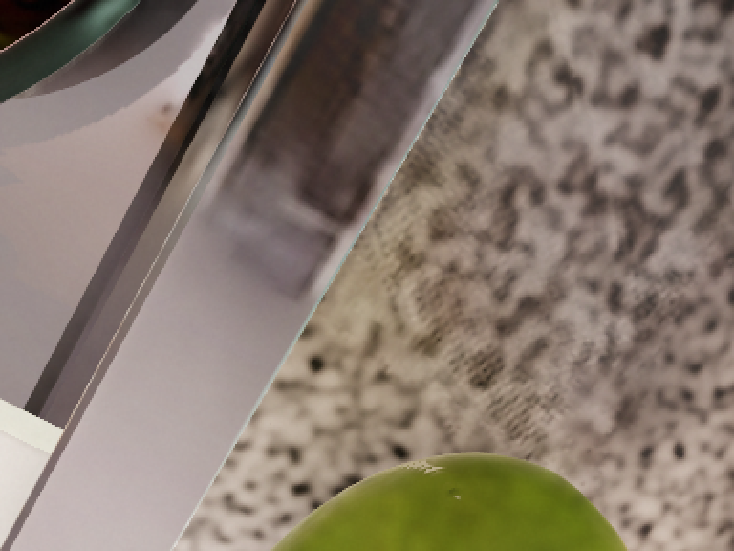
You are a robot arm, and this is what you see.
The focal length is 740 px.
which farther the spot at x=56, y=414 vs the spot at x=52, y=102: The spot at x=52, y=102
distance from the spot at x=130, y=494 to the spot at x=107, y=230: 22 cm
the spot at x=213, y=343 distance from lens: 11 cm
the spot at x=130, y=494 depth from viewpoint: 12 cm
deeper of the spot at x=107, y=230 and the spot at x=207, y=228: The spot at x=107, y=230
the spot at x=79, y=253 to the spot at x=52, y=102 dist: 6 cm
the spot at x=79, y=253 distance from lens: 32 cm
